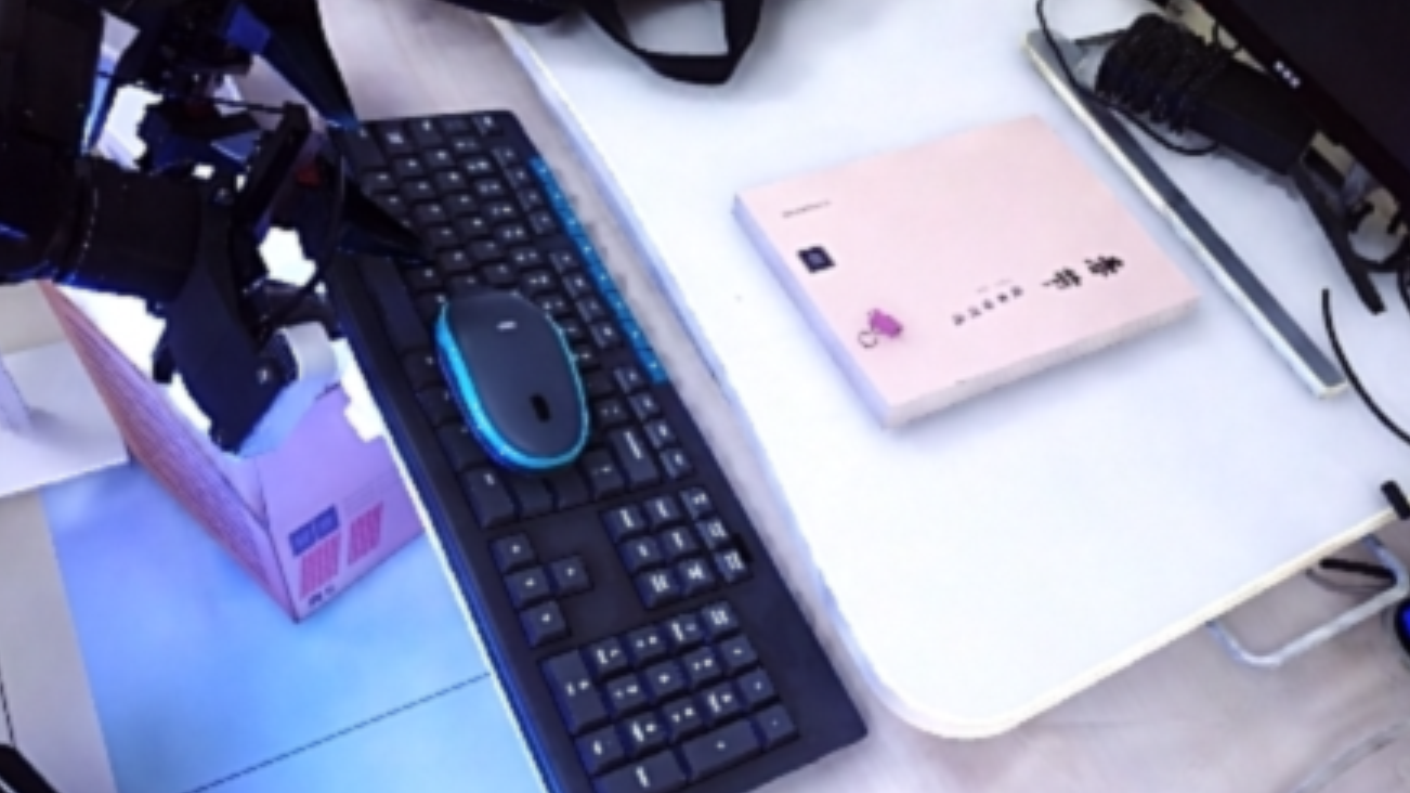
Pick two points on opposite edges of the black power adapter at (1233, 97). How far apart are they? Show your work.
Physical span ≈ 13.7 cm
Edge pixels: (1117, 39), (1315, 138)
Span in the image = √((1315 − 1117)² + (138 − 39)²) = 221 px
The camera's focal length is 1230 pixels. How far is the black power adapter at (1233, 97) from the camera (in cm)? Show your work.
Depth = focal length × physical span ÷ span in the image = 1230 × 13.7 ÷ 221 = 76.2 cm
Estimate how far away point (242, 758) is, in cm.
124.6
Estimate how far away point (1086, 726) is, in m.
0.601
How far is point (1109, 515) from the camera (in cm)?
60.4
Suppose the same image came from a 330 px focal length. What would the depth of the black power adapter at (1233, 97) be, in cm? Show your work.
Depth = focal length × physical span ÷ span in the image = 330 × 13.7 ÷ 221 = 20.5 cm
